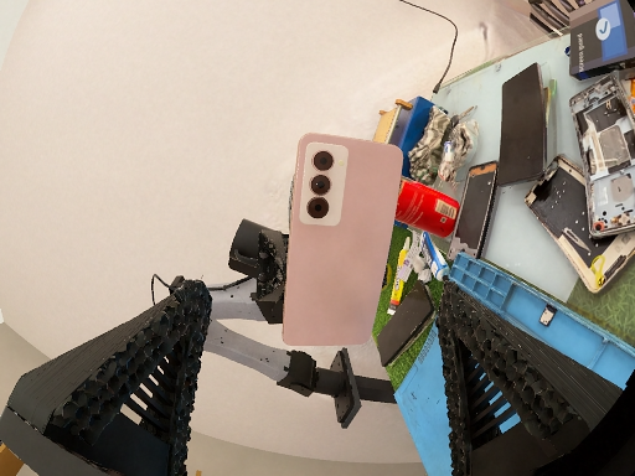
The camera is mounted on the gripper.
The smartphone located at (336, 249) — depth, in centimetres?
19.3 centimetres
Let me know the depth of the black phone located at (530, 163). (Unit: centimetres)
23.3 centimetres
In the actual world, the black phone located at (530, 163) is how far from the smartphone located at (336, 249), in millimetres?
237 millimetres
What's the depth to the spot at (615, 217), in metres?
0.130 metres
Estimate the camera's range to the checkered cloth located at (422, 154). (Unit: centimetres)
50.0 centimetres
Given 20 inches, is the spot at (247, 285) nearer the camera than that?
Yes
